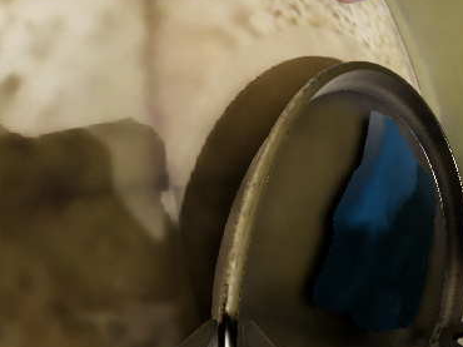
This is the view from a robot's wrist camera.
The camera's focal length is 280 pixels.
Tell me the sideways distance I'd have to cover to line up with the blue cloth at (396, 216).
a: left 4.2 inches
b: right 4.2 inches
b
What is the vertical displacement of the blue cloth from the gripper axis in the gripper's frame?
up 0.7 inches
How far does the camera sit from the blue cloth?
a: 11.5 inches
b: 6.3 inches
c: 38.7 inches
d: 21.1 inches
b
